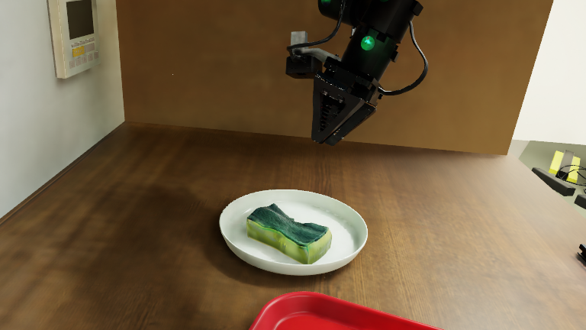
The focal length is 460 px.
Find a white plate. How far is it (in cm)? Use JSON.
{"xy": [295, 205], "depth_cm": 65.5}
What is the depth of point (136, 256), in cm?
52.1
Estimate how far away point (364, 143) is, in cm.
94.3
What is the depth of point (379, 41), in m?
0.561
